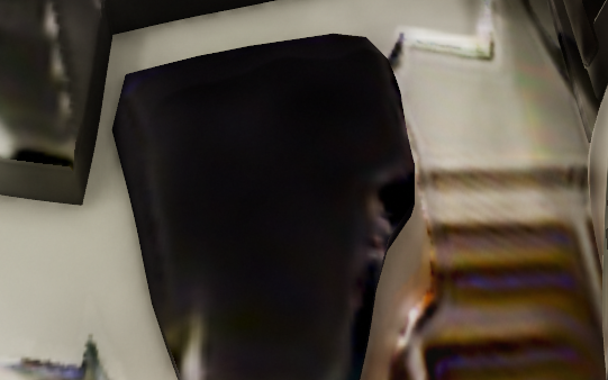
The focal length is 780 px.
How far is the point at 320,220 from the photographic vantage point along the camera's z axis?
13.7cm

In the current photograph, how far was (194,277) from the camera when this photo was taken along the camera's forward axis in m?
0.133

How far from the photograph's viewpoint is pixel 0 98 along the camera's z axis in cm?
14.0

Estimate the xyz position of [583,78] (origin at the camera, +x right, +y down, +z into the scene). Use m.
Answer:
(0.063, -0.025, 0.168)

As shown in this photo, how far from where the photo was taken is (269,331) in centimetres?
12.8

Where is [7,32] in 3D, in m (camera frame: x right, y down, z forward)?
(-0.050, -0.028, 0.147)

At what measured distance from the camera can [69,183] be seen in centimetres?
13.9

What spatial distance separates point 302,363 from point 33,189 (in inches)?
2.16

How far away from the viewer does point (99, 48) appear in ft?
0.501

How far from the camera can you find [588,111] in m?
0.162

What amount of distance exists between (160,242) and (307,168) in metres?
0.028

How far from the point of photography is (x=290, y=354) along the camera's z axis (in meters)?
0.126
